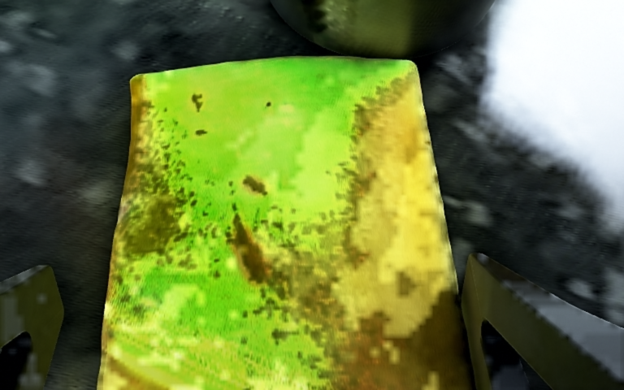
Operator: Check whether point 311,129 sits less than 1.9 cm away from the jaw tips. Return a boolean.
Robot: false
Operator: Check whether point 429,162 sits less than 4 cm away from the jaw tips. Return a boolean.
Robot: false
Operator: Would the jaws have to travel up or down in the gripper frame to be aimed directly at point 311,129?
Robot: up
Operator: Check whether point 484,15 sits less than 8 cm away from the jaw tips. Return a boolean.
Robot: false
